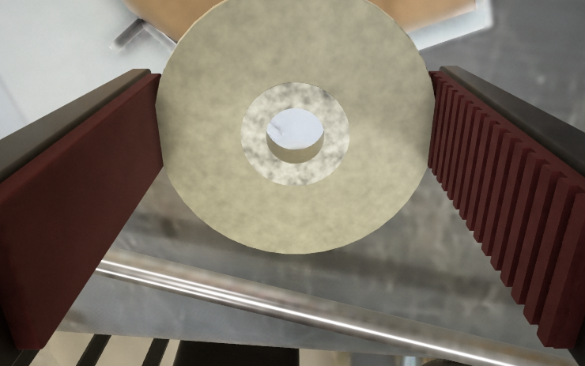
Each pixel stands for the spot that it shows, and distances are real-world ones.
- pixel (249, 126) distance from pixel (195, 357): 52 centimetres
- farthest of pixel (137, 177) and the long metal rod @ (484, 356): The long metal rod @ (484, 356)
- d(pixel (137, 177), the long metal rod @ (484, 356)): 21 centimetres
- measured depth of the pale yellow disc @ (382, 91): 11 centimetres
